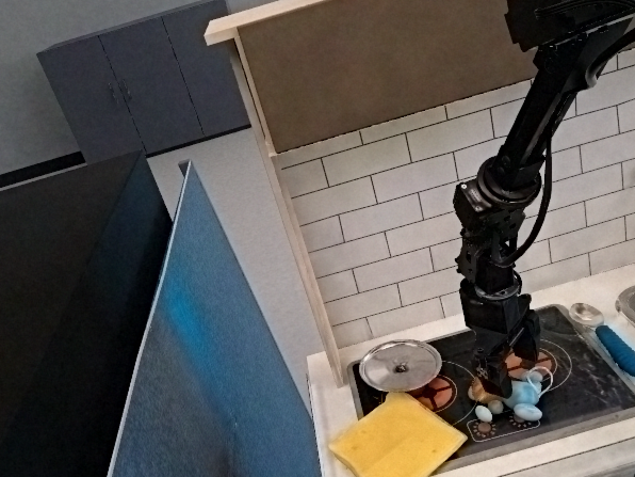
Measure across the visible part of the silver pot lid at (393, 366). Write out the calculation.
True size ~ 9.5 cm
Opposite edges: (359, 366), (441, 366)
Apparent size = 441 - 359 = 82 px
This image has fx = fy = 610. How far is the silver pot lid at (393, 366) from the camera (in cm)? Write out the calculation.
Depth = focal length * true size / apparent size = 610 * 9.5 / 82 = 70.7 cm
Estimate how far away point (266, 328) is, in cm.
147.2
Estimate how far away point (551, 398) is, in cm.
63.0
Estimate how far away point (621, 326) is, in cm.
70.2
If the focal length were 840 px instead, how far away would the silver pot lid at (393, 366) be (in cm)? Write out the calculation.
Depth = focal length * true size / apparent size = 840 * 9.5 / 82 = 97.3 cm
